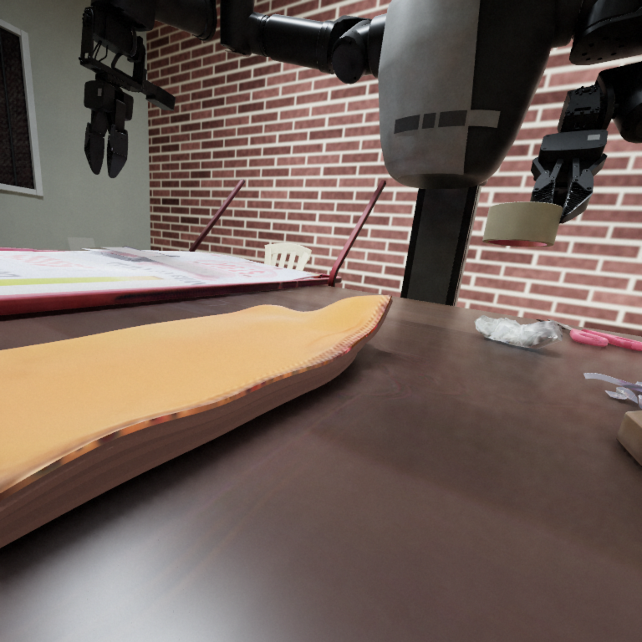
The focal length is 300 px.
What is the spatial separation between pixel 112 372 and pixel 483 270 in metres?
2.001

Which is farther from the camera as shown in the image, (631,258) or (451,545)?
(631,258)

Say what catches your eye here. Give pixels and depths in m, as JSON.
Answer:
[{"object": "folded orange cloth", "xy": [132, 425], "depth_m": 0.077}, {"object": "pink handled scissors", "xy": [617, 340], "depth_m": 0.337}, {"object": "framed price sign board", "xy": [26, 280], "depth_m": 0.269}, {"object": "white plastic chair", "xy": [282, 247], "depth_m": 2.222}, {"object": "tape roll", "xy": [505, 216], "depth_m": 0.427}]

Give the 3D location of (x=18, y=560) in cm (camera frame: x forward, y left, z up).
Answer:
(6.3, 6.3, -5.0)

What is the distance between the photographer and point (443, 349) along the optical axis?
255 mm

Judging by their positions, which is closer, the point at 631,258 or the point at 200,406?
the point at 200,406

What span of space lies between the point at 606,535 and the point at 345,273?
2171 mm

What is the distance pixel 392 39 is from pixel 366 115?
162.6cm

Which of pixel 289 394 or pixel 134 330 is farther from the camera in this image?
pixel 134 330

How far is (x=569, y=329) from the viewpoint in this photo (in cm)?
37.9

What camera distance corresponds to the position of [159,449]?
0.300 ft

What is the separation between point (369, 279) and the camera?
2137 millimetres

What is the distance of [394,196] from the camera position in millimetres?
1970

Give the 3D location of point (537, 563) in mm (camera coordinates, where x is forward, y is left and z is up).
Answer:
(74, -53, -60)

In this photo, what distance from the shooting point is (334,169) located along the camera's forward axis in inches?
84.13

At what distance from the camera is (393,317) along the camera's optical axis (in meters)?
0.371

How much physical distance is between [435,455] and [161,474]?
0.303 ft

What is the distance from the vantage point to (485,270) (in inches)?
70.45
